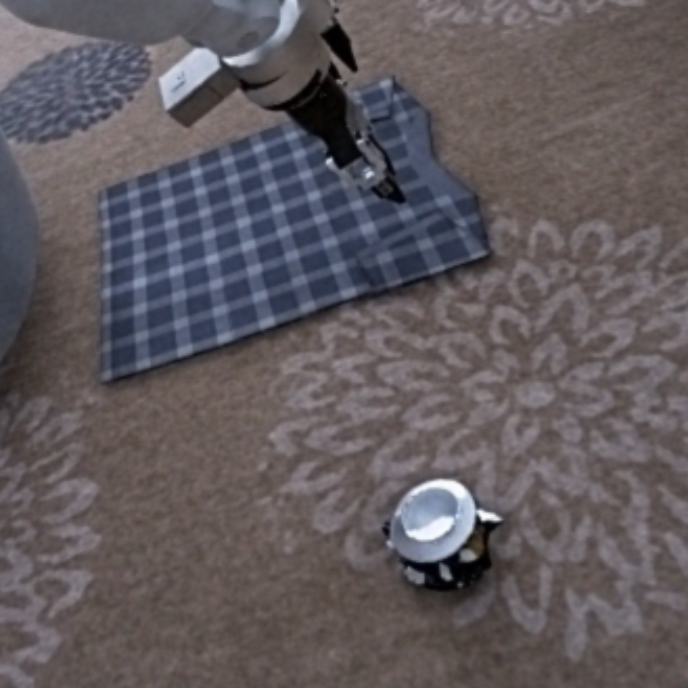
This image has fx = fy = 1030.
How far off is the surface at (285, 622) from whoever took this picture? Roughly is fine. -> 77 cm.
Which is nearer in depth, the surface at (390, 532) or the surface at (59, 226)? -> The surface at (390, 532).
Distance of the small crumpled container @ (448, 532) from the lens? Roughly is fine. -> 72 cm.
